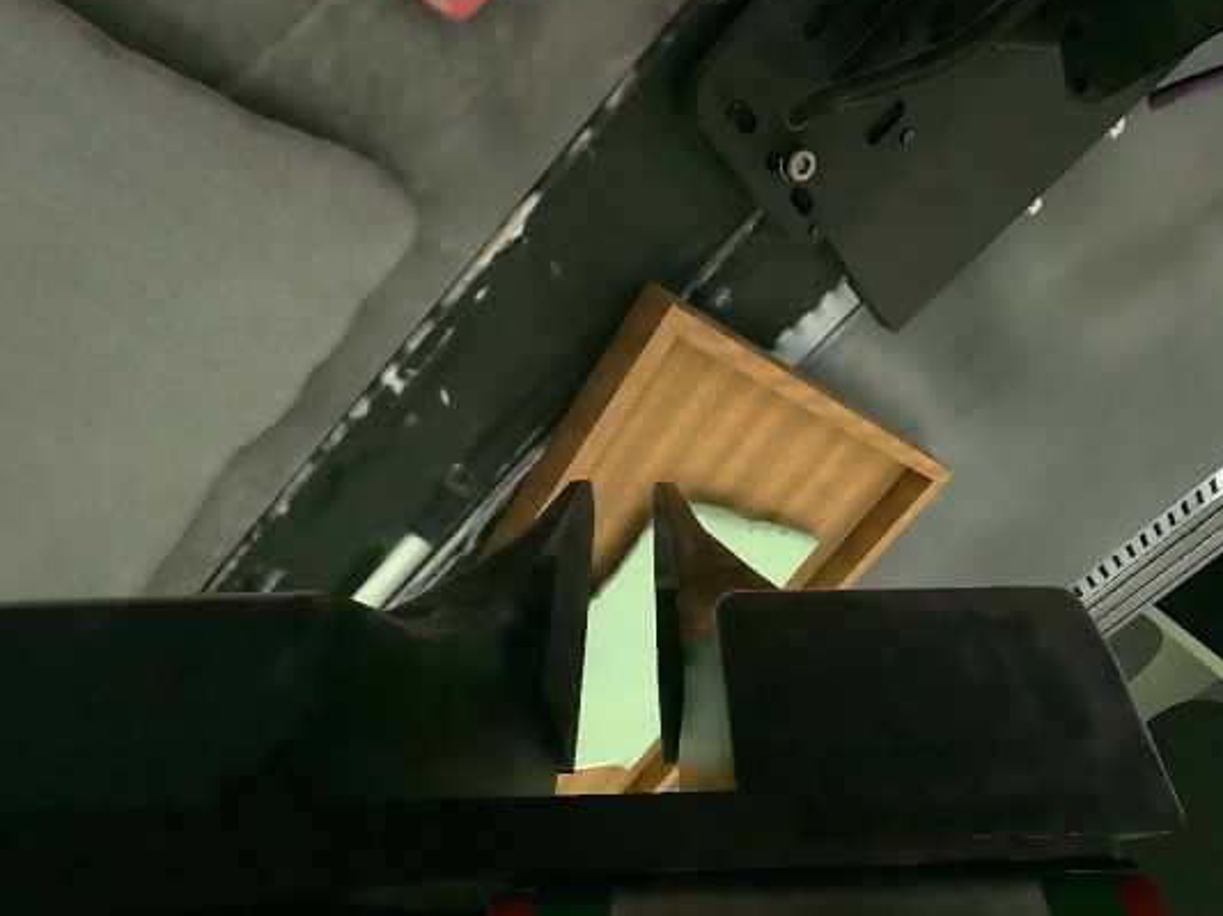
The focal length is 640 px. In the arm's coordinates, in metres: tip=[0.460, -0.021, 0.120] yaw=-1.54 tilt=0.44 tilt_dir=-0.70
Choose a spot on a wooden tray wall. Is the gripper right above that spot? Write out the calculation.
Wooden tray wall: at (886, 439)
Spot straight below the gripper: (532, 304)
Error right in the picture ≈ 0.145 m
Error up in the picture ≈ -0.069 m
Picture right, in the arm's axes = (cos(yaw), sin(yaw)) = (cos(-1.54), sin(-1.54)) = (0.031, -1.000)
Picture up, in the arm's axes = (-sin(yaw), cos(yaw)) = (1.000, 0.031)
Move = error right × picture right + error up × picture up = 0.145 × (0.031, -1.000) + (-0.069) × (1.000, 0.031) = (-0.065, -0.147) m
Goal = tip + move = (0.460, -0.021) + (-0.065, -0.147) = (0.395, -0.168) m
Length of the move = √((-0.065)² + (-0.147)²) = 0.161 m
Lined up (within 0.02 m)? 0.161 ≥ 0.02, so no
